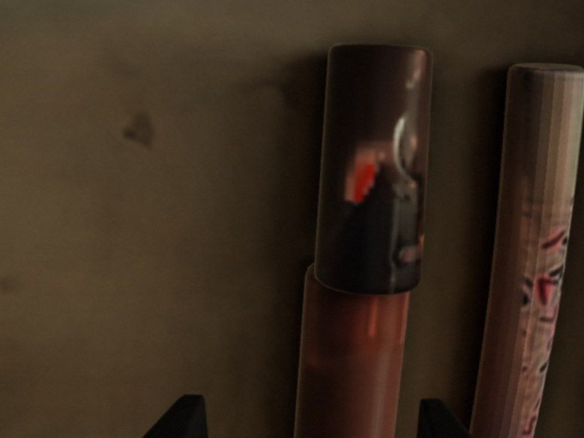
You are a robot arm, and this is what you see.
Could you say whether the surface at (384, 334) or the surface at (529, 205) is closer to the end effector tips? Reply in plain English.
Answer:
The jaws are nearer to one of the surface at (384, 334) and the surface at (529, 205), namely the surface at (384, 334).
What's the spacing between the jaw tips and the tube at pixel (526, 347)? Reply in plain English.
Answer:
The gap from the gripper tips to the tube at pixel (526, 347) is around 5.6 cm.
At what distance from the camera does the surface at (411, 161) appear? Reply in plain English.
Answer:
In this image, the depth of the surface at (411, 161) is roughly 12.8 cm.
If the gripper were to line up with the surface at (411, 161), would it shift left or right? Reply in plain English.
Answer:
Aligning the TCP with the surface at (411, 161) requires a shift to the right.
Looking at this wrist-camera photo, should the end effector go up or down to be pointed right at the surface at (411, 161)? Reply in plain English.
Answer:
Per the wrist feed, pointing the jaws at the surface at (411, 161) needs a move up.
